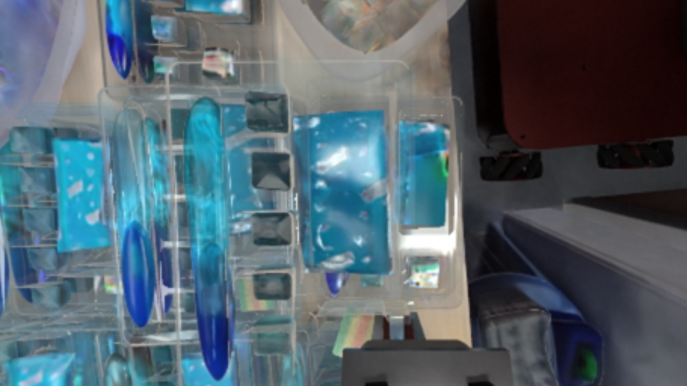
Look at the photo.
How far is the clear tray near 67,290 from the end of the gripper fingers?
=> 9.1 inches.
